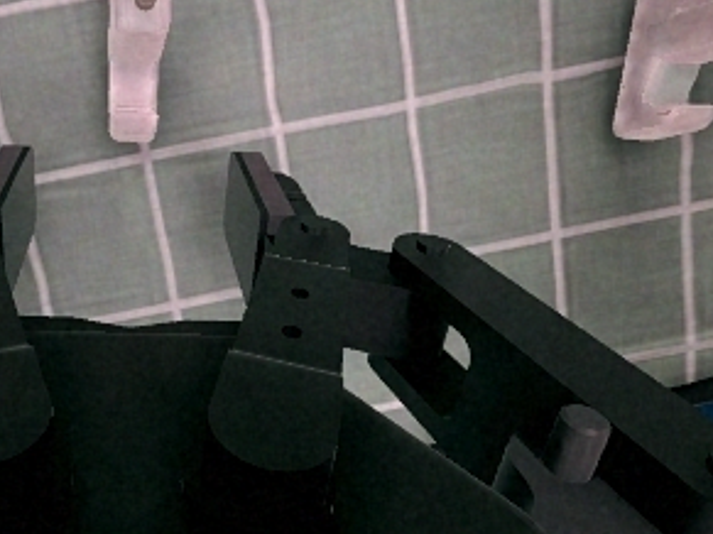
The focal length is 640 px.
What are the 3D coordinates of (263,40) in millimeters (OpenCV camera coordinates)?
(-26, -63, 176)

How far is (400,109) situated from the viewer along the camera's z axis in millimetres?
196

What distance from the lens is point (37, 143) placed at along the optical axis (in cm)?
16.3

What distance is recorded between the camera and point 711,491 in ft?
0.264

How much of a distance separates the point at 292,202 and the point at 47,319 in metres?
0.066

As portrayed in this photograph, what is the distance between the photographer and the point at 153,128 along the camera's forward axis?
0.154 m

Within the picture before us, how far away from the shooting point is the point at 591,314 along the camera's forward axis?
23.7 cm

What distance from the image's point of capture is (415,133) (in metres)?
0.200

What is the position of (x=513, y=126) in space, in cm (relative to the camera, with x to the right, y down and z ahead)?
(4.0, -4.2, 20.9)

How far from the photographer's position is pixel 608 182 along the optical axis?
0.224 metres

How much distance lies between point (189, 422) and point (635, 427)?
4.9 centimetres

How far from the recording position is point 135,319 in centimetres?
18.9

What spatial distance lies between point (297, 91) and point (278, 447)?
141 millimetres

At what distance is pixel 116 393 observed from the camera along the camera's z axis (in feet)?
0.233

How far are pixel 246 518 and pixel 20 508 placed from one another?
20mm

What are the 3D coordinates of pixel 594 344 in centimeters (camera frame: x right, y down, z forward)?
(2.8, 0.9, 10.1)
